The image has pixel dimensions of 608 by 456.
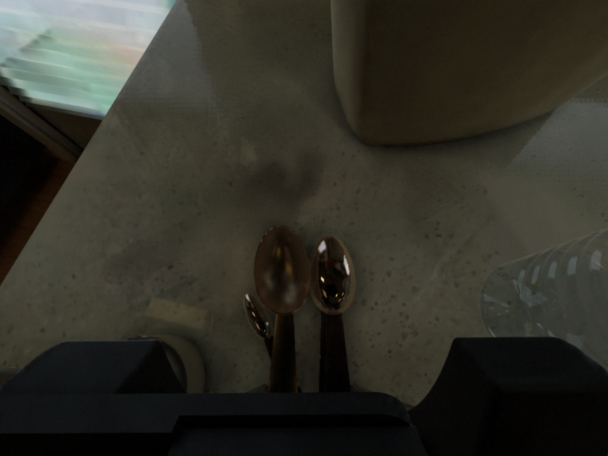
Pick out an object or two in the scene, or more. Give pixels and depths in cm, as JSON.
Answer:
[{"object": "measuring spoons", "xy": [283, 266], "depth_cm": 16.9}, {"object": "metal measuring cup", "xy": [196, 372], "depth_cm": 15.3}]

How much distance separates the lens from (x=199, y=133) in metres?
0.232

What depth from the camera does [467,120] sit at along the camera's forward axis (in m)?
0.193

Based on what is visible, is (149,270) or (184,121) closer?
(149,270)

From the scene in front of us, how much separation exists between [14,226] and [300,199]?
5.378 feet

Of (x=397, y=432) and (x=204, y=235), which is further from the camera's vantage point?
(x=204, y=235)

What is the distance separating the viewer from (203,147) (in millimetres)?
227

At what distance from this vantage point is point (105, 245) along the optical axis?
0.197 m

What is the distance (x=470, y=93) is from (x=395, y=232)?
0.100 meters

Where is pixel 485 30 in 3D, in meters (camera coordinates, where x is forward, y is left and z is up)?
(0.124, -0.085, 0.093)

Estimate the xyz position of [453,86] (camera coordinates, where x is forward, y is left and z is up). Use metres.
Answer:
(0.158, -0.089, 0.084)

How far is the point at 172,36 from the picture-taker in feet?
0.906

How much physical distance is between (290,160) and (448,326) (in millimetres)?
169

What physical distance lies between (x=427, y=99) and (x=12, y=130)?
5.237ft

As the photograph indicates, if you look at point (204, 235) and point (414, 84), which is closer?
point (414, 84)

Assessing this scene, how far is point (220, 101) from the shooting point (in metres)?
0.245

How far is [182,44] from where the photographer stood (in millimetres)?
272

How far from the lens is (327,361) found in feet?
0.477
